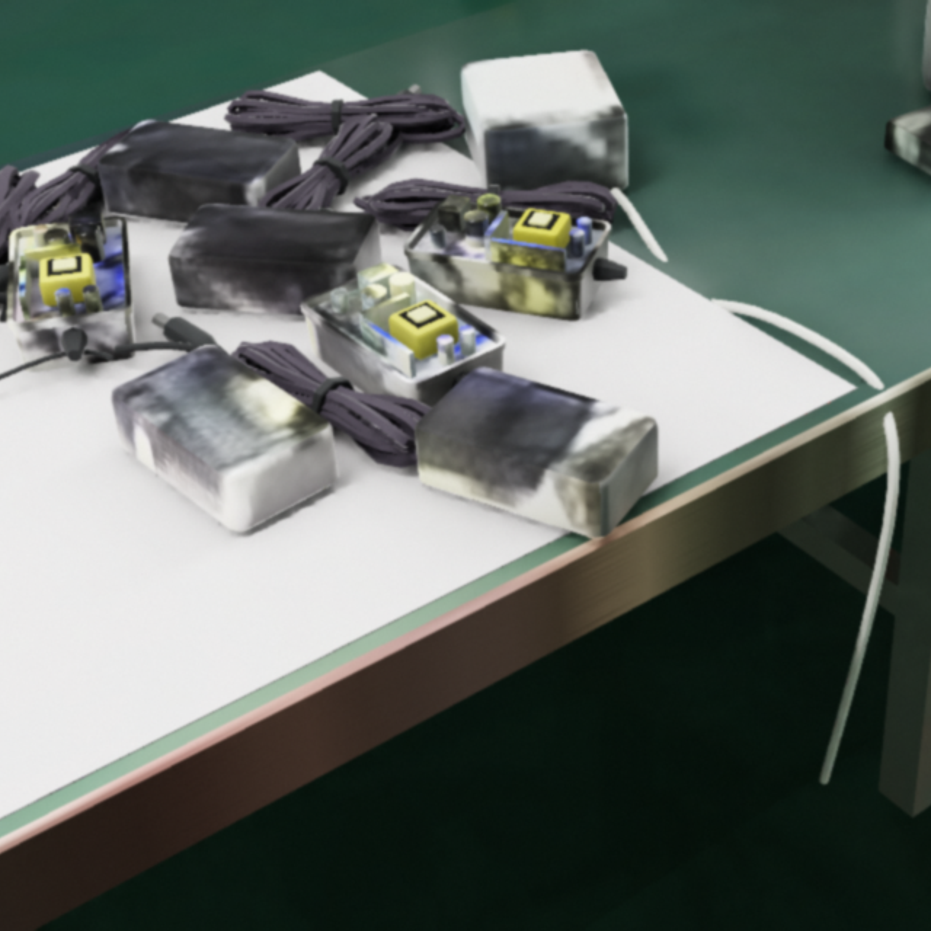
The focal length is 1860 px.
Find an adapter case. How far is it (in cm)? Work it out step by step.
Pixel: (573, 472)
Edge pixels: (426, 414), (649, 485)
Size in pixels = sqrt((649 - 426)**2 + (485 - 414)**2) = 234 px
Physical size ~ 7.4 cm
Distance from the camera = focal length * physical size / size in pixels = 1860 * 7.4 / 234 = 58.8 cm
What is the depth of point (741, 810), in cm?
154.3
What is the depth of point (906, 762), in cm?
151.2
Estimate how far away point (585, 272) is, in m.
0.666
